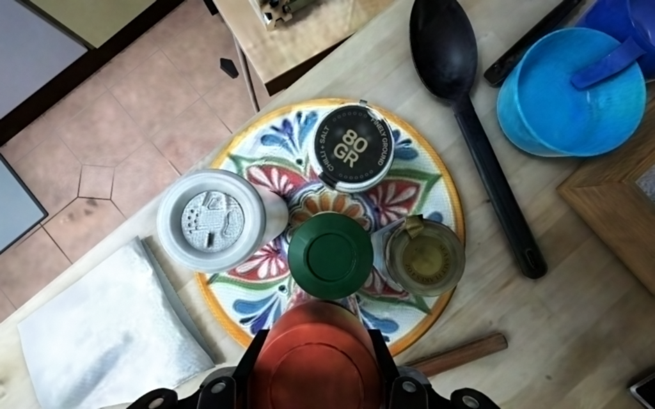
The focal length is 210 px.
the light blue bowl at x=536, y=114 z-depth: 22 centimeters
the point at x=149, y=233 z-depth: 22 centimeters
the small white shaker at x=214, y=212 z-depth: 10 centimeters
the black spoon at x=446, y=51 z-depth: 22 centimeters
